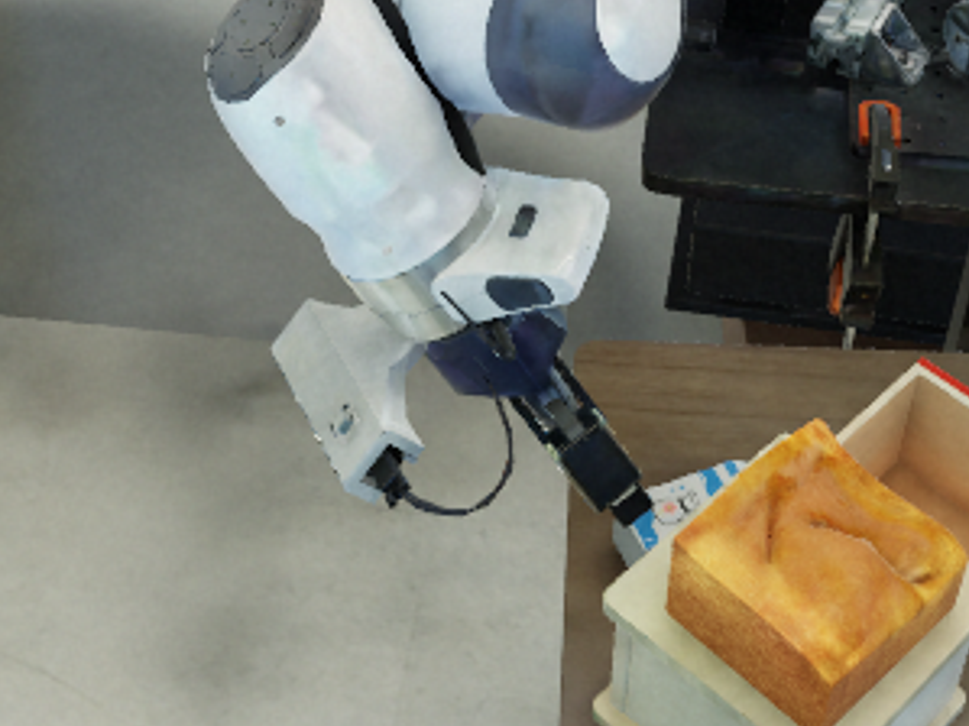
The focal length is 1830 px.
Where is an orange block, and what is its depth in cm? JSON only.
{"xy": [831, 630], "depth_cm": 84.4}
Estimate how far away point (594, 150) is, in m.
2.395
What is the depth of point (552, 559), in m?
1.915
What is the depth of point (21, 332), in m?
2.085
